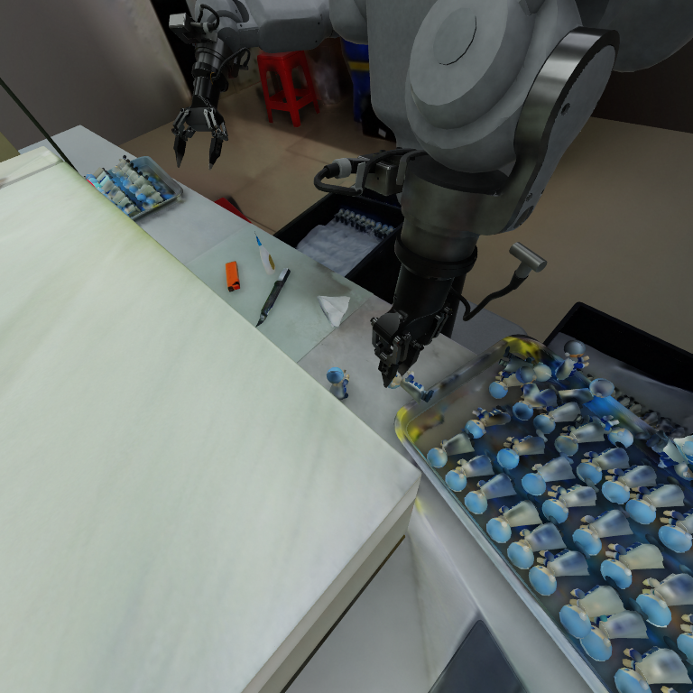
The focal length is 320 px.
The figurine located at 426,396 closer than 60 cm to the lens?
Yes.

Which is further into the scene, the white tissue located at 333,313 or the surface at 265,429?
The white tissue located at 333,313.

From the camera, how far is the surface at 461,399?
Around 45.8 cm.

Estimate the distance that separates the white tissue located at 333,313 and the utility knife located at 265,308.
Around 13.2 cm.

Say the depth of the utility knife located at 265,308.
Around 60.3 cm.

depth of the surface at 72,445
Around 18.4 cm.

